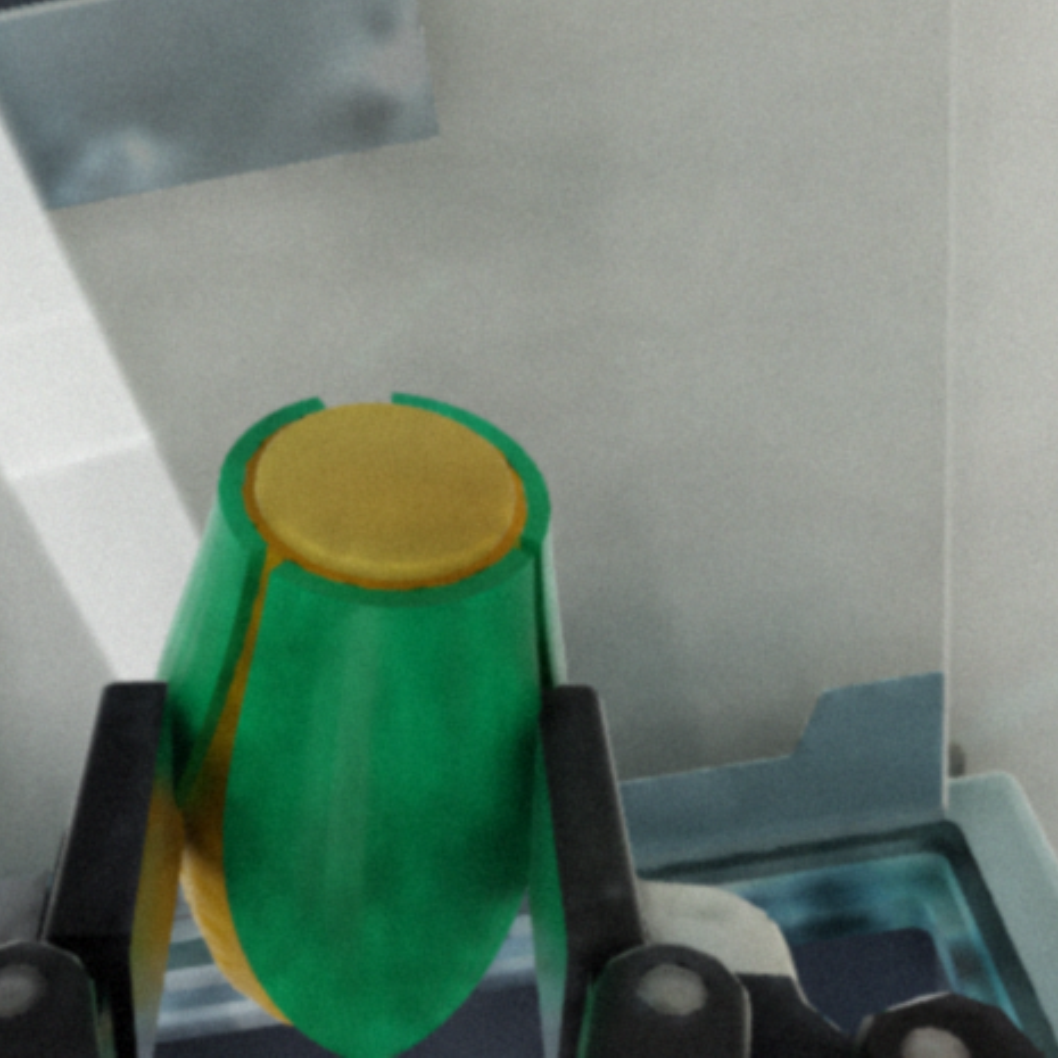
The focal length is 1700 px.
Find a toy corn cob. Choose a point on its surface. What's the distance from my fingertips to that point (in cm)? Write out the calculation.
Where the fingertips would meet: pixel (351, 747), depth ≈ 17.4 cm
Toy corn cob: pixel (312, 899), depth ≈ 16.2 cm
Forward = object depth - fingertip depth = 16.2 - 17.4 = -1.2 cm
Right of the fingertips ≈ -0.4 cm
Down from the fingertips ≈ 1.3 cm
Distance = sqrt(forward^2 + right^2 + down^2) = sqrt((-1.2)^2 + (-0.4)^2 + 1.3^2) = 1.8 cm
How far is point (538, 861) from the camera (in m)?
0.160
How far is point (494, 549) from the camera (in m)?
0.153
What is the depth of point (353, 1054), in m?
0.178
